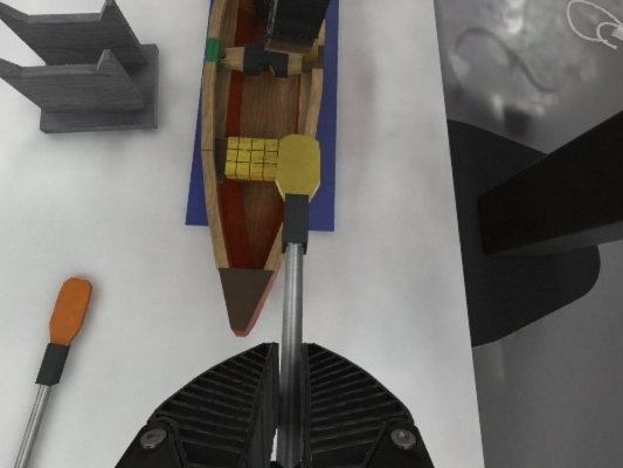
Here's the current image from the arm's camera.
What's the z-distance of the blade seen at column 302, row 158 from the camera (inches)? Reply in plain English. Looks like 7.5 inches.
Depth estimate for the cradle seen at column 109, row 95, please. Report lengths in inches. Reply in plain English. Maybe 11.2 inches.
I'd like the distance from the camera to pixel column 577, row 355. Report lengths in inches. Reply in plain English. Looks like 40.5 inches.
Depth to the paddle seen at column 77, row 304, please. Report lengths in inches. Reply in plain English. Depth: 10.7 inches.
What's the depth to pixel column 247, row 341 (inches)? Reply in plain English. 11.0 inches from the camera.
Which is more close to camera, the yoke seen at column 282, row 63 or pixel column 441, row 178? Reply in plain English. The yoke seen at column 282, row 63, by the look of it.
